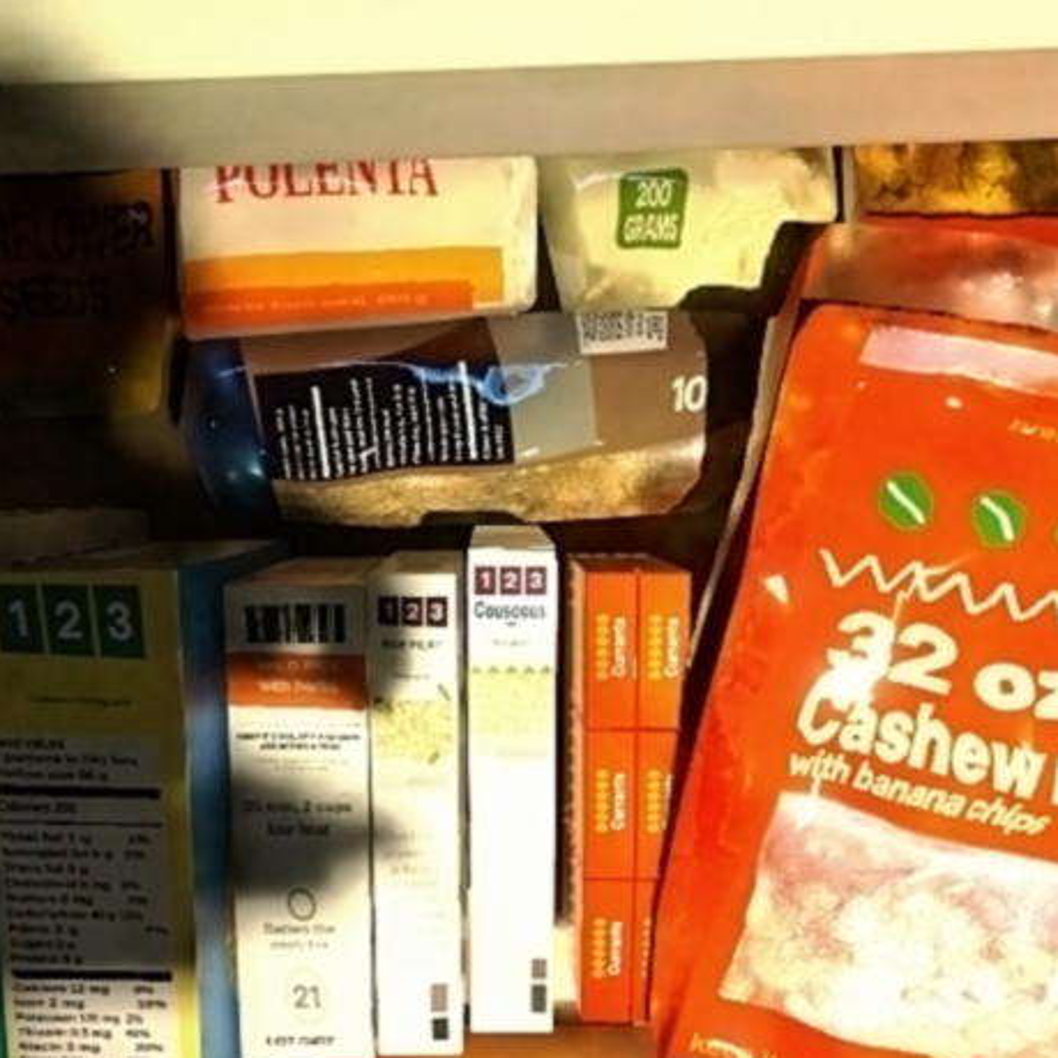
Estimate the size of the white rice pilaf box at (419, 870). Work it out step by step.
Physical span ~ 16.8 cm
Edge pixels: (413, 551), (423, 1055)
Apparent span = sqrt((423 - 413)**2 + (1055 - 551)**2) = 504 px
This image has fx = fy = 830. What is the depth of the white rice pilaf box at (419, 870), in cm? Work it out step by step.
Depth = focal length * physical span / apparent span = 830 * 16.8 / 504 = 27.7 cm
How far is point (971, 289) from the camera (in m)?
0.252
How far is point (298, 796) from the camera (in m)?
0.264
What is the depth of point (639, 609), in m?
0.277
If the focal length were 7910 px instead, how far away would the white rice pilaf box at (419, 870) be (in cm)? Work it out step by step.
Depth = focal length * physical span / apparent span = 7910 * 16.8 / 504 = 263.7 cm
